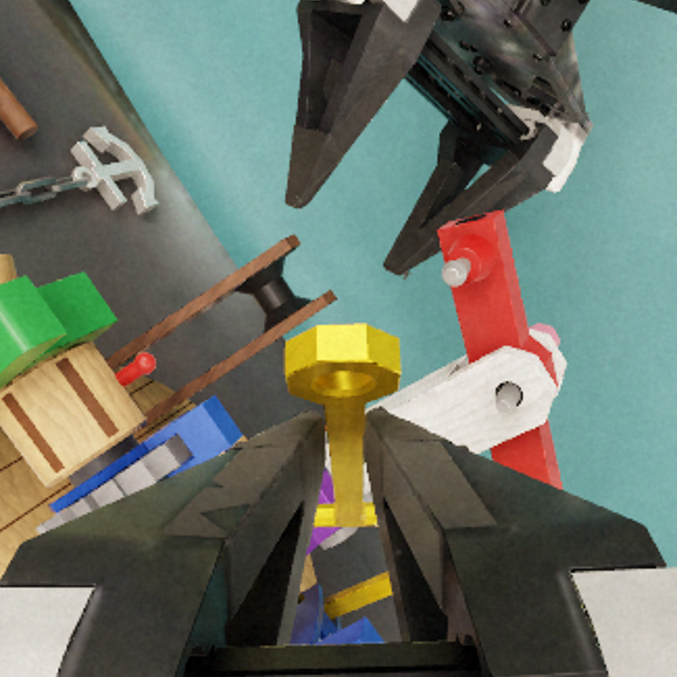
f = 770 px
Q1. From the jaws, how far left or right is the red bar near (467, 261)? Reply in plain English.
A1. Maybe 4.4cm to the right.

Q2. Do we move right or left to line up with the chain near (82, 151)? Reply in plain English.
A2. left

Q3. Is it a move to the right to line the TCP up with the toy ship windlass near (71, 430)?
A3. Nope.

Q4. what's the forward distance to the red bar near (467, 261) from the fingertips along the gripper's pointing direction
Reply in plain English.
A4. About 12.2cm along the axis.

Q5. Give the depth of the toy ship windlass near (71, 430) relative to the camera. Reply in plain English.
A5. It's roughly 26.9cm from the lens.

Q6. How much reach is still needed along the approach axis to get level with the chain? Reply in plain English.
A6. 37.1cm or so.

